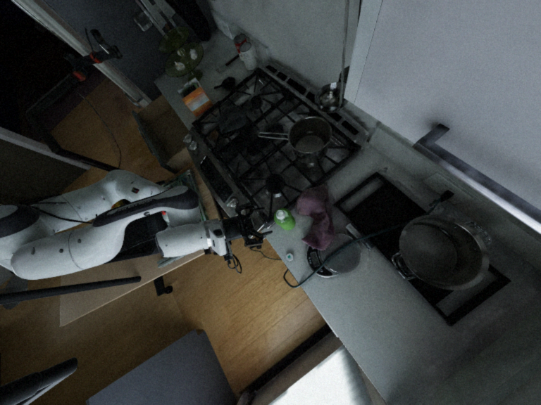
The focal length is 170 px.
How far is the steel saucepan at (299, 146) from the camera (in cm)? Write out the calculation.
True span ≈ 16.3 cm
Edges: (292, 125), (304, 162)
Apparent span = √((304 - 292)² + (162 - 125)²) = 39 px
Distance = focal length · true span / apparent span = 170 · 16.3 / 39 = 71.1 cm
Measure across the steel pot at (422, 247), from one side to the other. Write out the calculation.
True span ≈ 21.6 cm
Edges: (433, 286), (448, 216)
Apparent span = √((448 - 433)² + (286 - 216)²) = 72 px
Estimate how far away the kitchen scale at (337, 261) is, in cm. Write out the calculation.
True span ≈ 17.5 cm
Edges: (320, 276), (361, 251)
Apparent span = √((361 - 320)² + (276 - 251)²) = 48 px
Distance = focal length · true span / apparent span = 170 · 17.5 / 48 = 62.0 cm
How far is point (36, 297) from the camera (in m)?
0.628
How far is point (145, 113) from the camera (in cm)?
136.6
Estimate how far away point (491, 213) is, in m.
0.526
